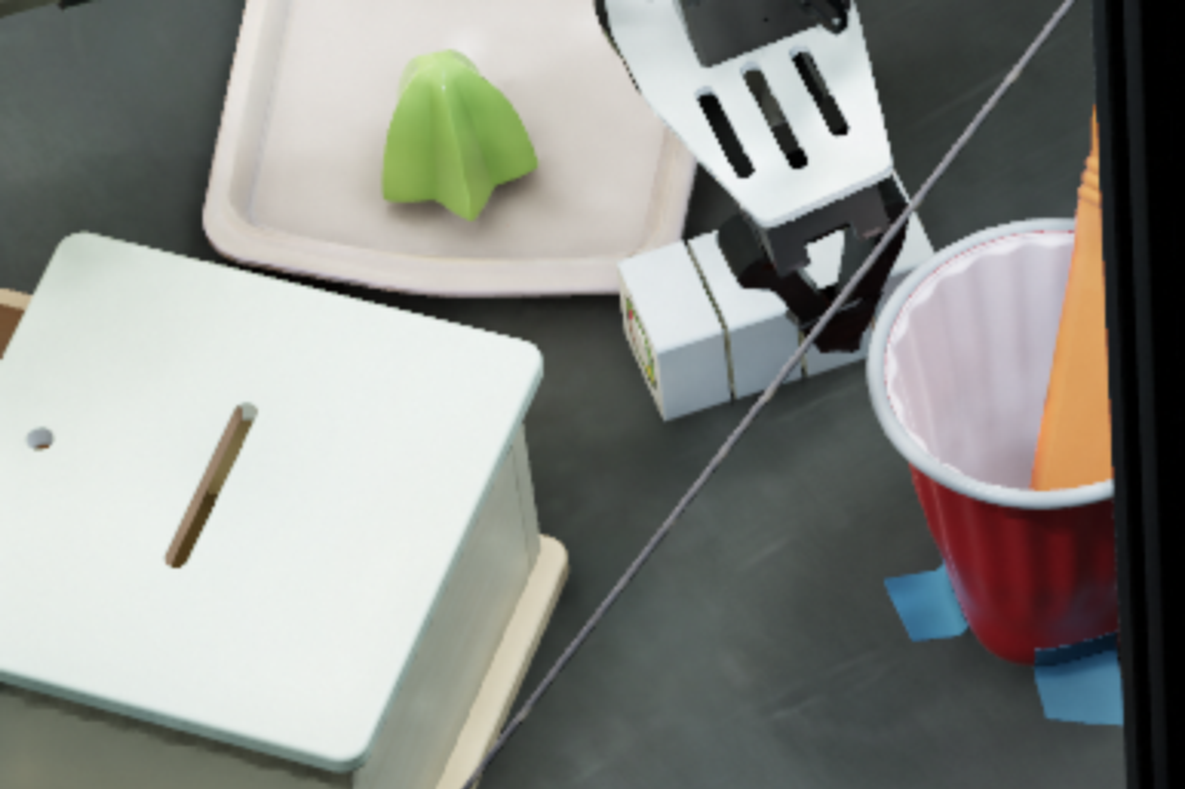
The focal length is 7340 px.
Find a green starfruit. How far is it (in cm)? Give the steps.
Location: (471, 155)
Edge pixels: (393, 119), (533, 151)
Size in pixels = sqrt((533 - 393)^2 + (151 - 119)^2) = 144 px
True size: about 4.6 cm
Distance from the camera = focal length * true size / size in pixels = 7340 * 4.6 / 144 = 234.5 cm
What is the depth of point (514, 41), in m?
2.311
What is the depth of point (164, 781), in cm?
209.0
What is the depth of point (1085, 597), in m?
2.130
